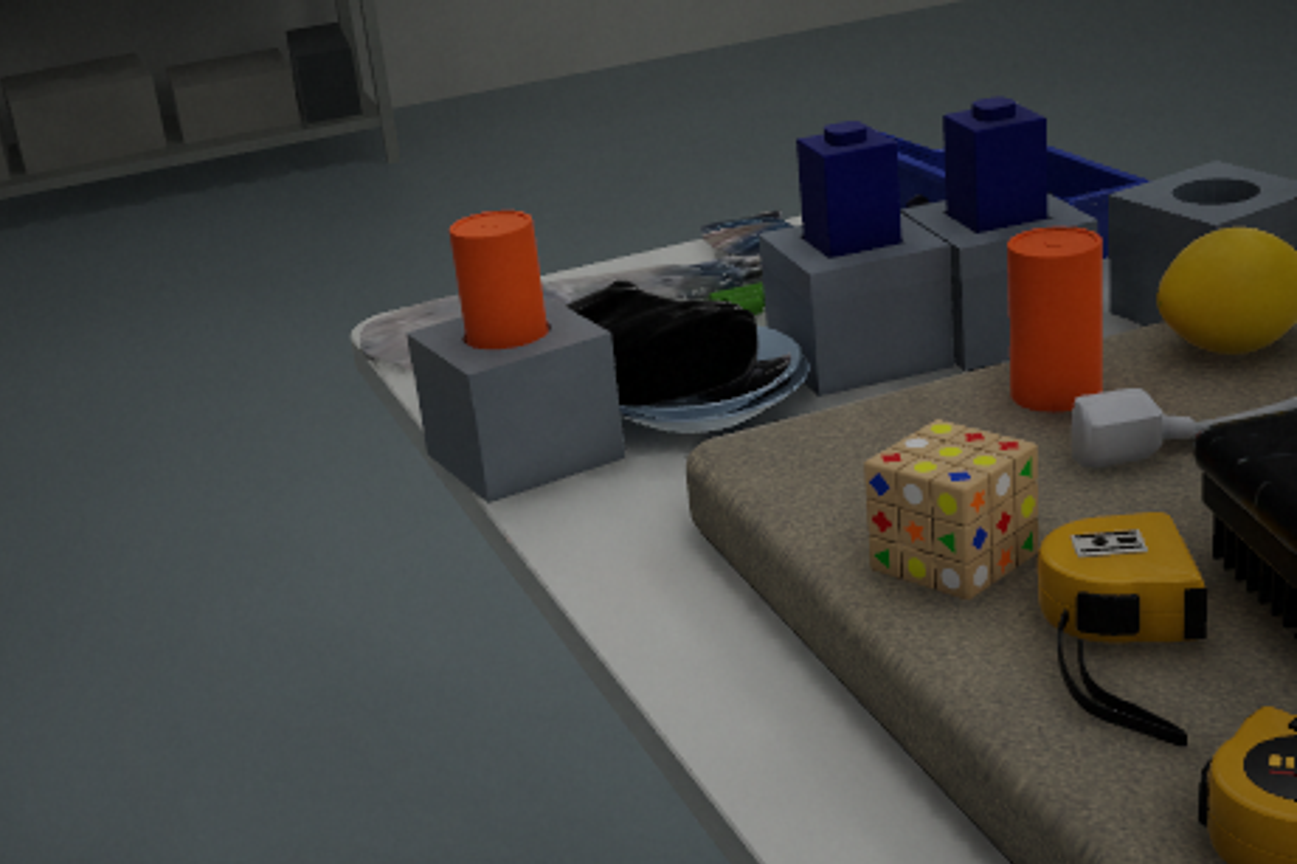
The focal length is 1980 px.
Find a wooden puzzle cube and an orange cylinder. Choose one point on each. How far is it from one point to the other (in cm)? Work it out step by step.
Wooden puzzle cube: pixel (966, 507), depth: about 86.3 cm
Orange cylinder: pixel (1073, 294), depth: about 102.1 cm
Gap in the image plane: about 14.2 cm
Depth gap = 102.1 - 86.3 = 15.8 cm
Distance = sqrt(gap in the image plane^2 + depth gap^2) = sqrt(14.2^2 + 15.8^2) = 21.2 cm
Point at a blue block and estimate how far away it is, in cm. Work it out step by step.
Pixel: (1008, 153)
Edge pixels: (993, 98), (997, 230)
Size in the image = sqrt((997 - 993)^2 + (230 - 98)^2) = 132 px
Physical size: about 8.0 cm
Depth = focal length * physical size / size in the image = 1980 * 8.0 / 132 = 120.0 cm
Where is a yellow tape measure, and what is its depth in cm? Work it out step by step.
Pixel: (1149, 572)
Edge pixels: (1058, 629), (1206, 629)
Size in the image = 1206 - 1058 = 148 px
Physical size: about 6.0 cm
Depth = focal length * physical size / size in the image = 1980 * 6.0 / 148 = 80.3 cm
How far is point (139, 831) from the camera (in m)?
2.197
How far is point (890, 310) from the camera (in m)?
1.216
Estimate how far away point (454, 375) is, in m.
1.133
